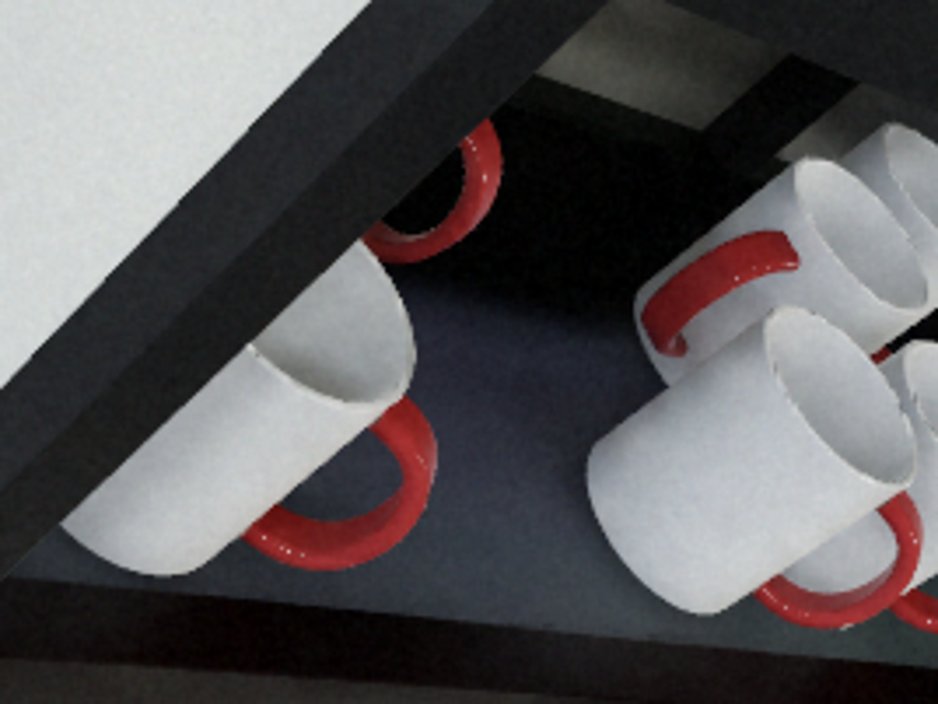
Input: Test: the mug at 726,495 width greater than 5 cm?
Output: yes
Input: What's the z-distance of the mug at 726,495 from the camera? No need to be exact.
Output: ~78 cm
